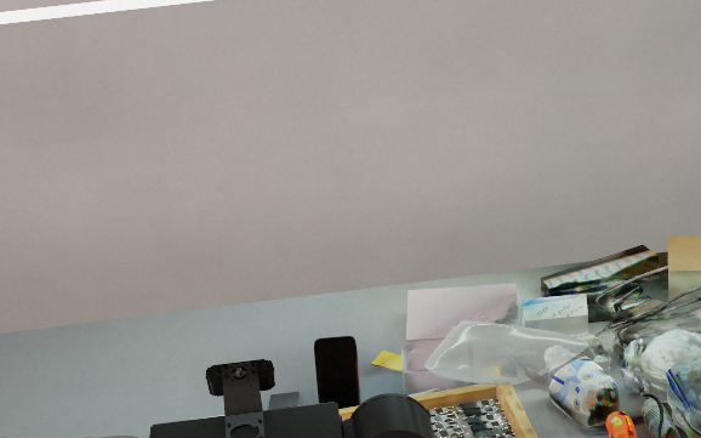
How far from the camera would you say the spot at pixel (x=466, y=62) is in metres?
Roughly 4.49 m
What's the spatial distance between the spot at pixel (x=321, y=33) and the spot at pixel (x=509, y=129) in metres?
Roughly 0.53 m
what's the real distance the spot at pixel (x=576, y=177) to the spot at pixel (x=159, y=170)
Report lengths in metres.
Roughly 1.05 m
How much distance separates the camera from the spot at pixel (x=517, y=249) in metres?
Roughly 4.72 m
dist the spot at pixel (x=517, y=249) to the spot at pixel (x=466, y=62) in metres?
Roughly 0.54 m
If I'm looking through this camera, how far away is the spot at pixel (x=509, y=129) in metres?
Roughly 4.57 m
